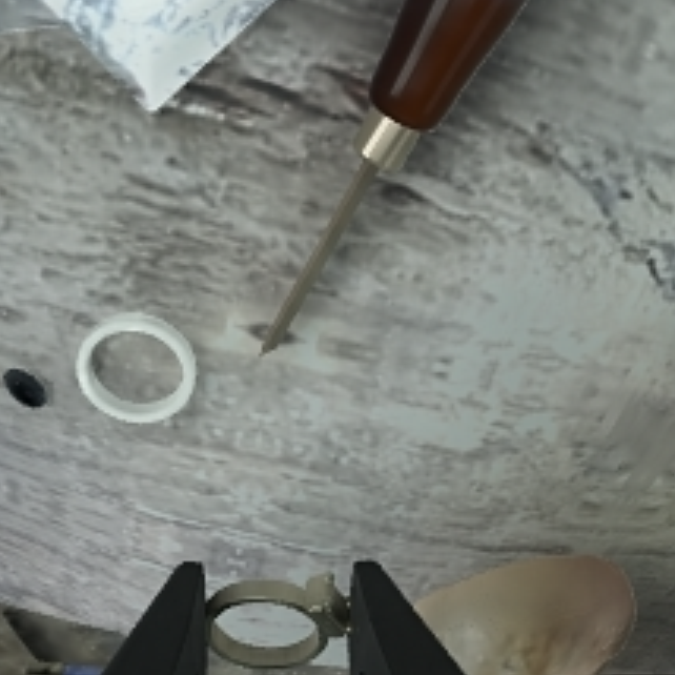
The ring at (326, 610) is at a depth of 9.0 centimetres.
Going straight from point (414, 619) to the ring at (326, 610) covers 1.7 centimetres.
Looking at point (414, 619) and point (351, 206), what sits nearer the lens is point (414, 619).
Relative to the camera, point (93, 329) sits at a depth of 12.0 centimetres.
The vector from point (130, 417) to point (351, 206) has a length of 5.5 centimetres.
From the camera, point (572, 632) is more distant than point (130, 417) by 2.1 centimetres.
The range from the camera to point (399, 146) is 10.2 centimetres.
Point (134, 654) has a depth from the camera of 6.7 centimetres.
